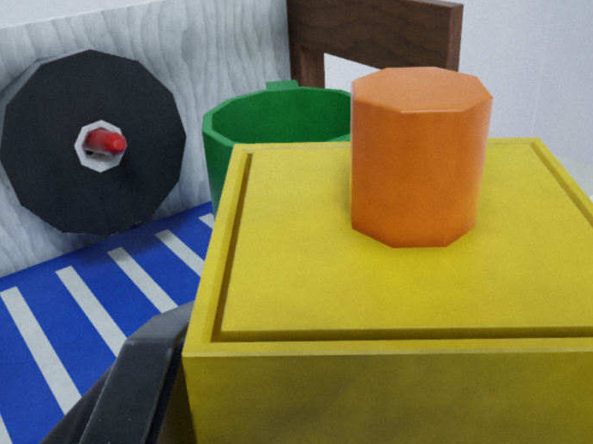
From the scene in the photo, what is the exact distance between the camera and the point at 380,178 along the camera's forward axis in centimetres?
7.4

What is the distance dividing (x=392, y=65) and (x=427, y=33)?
0.020 m

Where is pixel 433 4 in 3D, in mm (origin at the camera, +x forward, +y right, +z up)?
(194, 43, 69)

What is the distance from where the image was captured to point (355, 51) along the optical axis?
0.760 ft

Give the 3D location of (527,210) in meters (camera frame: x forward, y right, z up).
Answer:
(0.083, 0.031, 0.002)

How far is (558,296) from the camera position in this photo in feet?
0.221

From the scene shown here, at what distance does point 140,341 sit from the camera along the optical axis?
74mm

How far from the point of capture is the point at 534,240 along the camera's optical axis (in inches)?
3.03

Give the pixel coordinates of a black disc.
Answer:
(139, 180)

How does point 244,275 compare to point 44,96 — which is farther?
point 44,96

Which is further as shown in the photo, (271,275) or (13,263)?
(13,263)

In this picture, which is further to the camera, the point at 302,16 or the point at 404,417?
the point at 302,16

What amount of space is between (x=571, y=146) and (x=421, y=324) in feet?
4.881

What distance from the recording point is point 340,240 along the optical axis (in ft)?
0.257

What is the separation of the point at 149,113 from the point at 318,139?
6.4 cm

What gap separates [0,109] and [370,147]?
0.157m

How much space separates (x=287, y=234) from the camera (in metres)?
0.080

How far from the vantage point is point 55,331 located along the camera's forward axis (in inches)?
7.85
